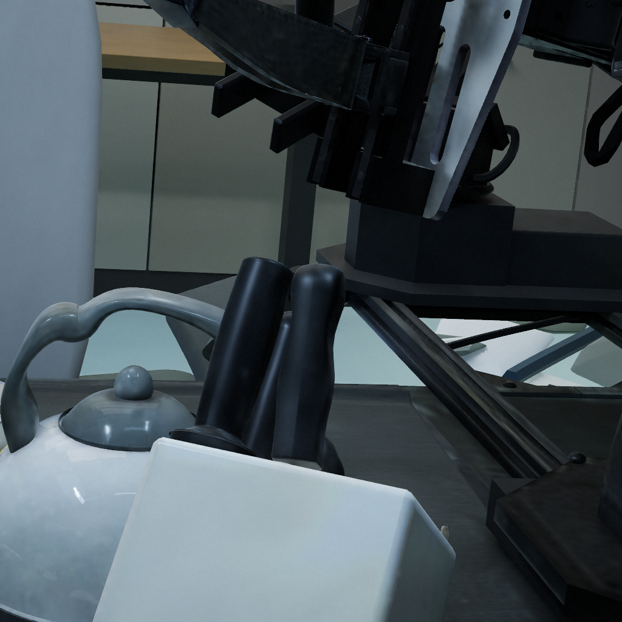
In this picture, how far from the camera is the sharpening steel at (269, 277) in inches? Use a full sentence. The camera is separated from the sharpening steel at (269, 277) by 16.6 inches.
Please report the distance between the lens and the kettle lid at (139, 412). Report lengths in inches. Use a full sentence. The z-distance from the camera to the kettle lid at (139, 412) is 23.5 inches.
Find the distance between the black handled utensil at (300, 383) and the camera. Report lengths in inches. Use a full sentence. The black handled utensil at (300, 383) sits 15.9 inches from the camera.
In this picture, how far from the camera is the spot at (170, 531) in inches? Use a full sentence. Seen from the camera, the spot at (170, 531) lies at a depth of 15.5 inches.
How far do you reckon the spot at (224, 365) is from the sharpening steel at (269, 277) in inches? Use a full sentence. distance from the spot at (224, 365) to the sharpening steel at (269, 277) is roughly 1.1 inches
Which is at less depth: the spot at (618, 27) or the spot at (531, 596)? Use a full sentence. Of the spot at (618, 27) and the spot at (531, 596), the shallower in depth is the spot at (618, 27).
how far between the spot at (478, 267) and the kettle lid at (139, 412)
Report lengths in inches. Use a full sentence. The spot at (478, 267) and the kettle lid at (139, 412) are 21.6 inches apart.
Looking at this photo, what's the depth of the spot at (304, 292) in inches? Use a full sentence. The spot at (304, 292) lies at roughly 16.1 inches from the camera.
